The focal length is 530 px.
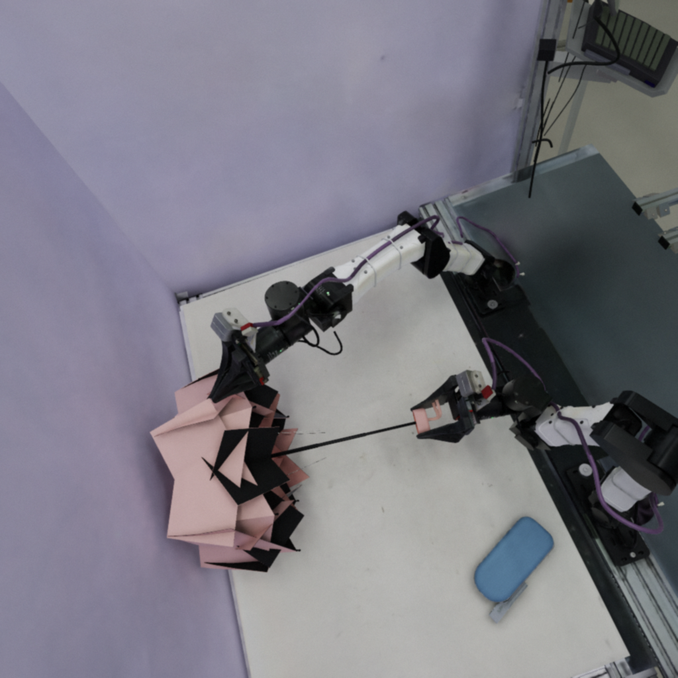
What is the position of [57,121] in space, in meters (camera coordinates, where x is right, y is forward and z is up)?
(-0.532, 0.995, 0.411)

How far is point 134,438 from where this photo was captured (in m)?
0.930

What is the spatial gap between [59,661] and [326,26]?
107.1 cm

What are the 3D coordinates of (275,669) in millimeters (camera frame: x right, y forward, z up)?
(-126, 1050, -659)

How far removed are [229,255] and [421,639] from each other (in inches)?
40.35

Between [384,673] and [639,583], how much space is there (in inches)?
20.61

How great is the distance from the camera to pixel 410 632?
1.042m

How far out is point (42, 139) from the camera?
990 millimetres

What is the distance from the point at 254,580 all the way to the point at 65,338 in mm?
655

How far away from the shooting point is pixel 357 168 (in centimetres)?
132.1

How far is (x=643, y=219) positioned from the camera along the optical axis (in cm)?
137.8

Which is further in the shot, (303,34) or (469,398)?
(303,34)

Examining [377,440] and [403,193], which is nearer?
[377,440]

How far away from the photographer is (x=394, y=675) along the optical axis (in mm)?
1014

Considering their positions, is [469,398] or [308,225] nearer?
[469,398]

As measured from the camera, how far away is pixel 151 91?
1.001m

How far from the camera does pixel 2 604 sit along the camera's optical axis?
51.3cm
